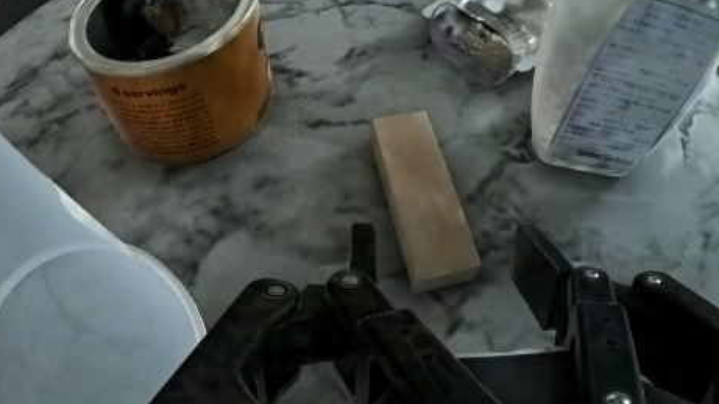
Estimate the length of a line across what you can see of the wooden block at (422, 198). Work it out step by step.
True size: about 2.7 cm
Edges: (390, 208), (455, 190)
Apparent size = sqrt((455 - 390)^2 + (208 - 190)^2) = 67 px
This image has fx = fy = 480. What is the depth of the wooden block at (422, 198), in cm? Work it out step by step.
Distance = focal length * true size / apparent size = 480 * 2.7 / 67 = 19.3 cm
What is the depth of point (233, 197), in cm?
20.1
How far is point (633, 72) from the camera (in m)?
0.154
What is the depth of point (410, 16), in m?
0.272
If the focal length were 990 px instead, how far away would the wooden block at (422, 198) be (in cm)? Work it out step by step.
Distance = focal length * true size / apparent size = 990 * 2.7 / 67 = 39.9 cm
